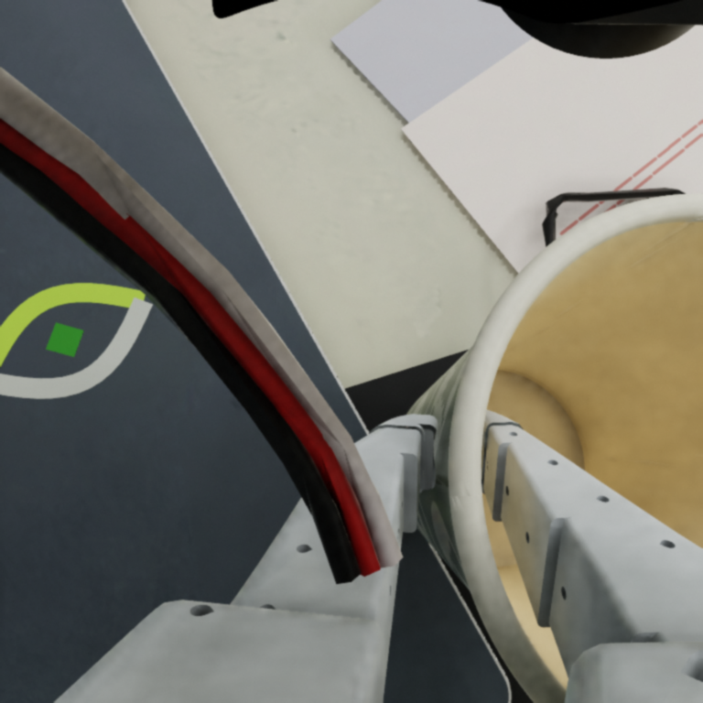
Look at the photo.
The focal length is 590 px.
**Question:** How far does the camera sit from point x=108, y=628?
**Answer:** 19.2 centimetres

**Question:** Estimate depth: point x=632, y=369.
**Answer:** 14.1 centimetres

**Question:** the depth at point x=620, y=362?
**Answer:** 14.2 centimetres

**Question:** Give the depth of point x=431, y=638 relative to the camera.
**Answer:** 20.4 centimetres

**Question:** how far past point x=91, y=596 is point x=540, y=232, depth-wise
**Answer:** 4.2 centimetres

**Question:** Tell me how far into the scene point x=36, y=579 sits, measured from the camera.
**Answer:** 19.1 centimetres

